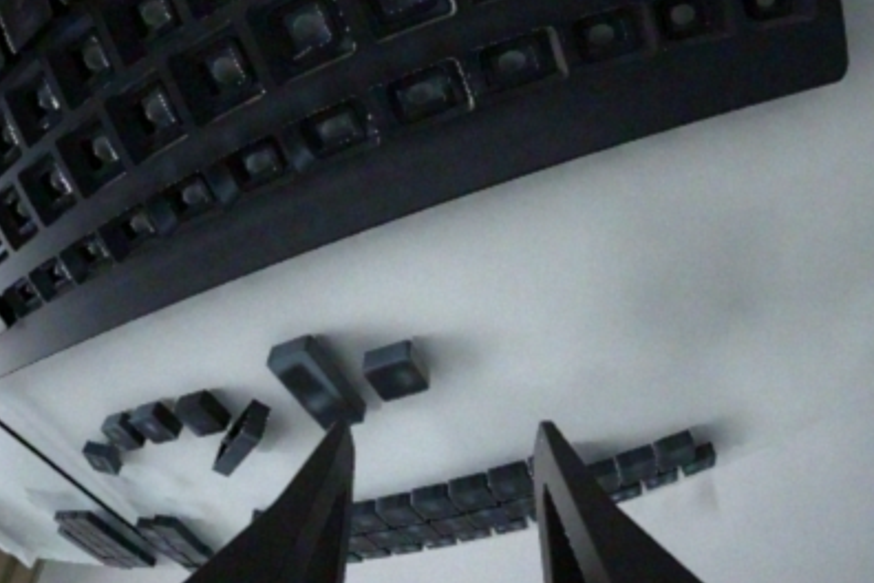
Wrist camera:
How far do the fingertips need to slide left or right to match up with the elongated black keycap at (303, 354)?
4.0 centimeters left
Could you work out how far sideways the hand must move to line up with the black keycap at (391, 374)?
1.5 centimeters left
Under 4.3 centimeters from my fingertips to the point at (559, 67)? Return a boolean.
False
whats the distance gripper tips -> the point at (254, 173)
7.6 centimeters
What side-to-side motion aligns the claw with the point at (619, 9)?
3.3 centimeters right
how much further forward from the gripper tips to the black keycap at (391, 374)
2.5 centimeters
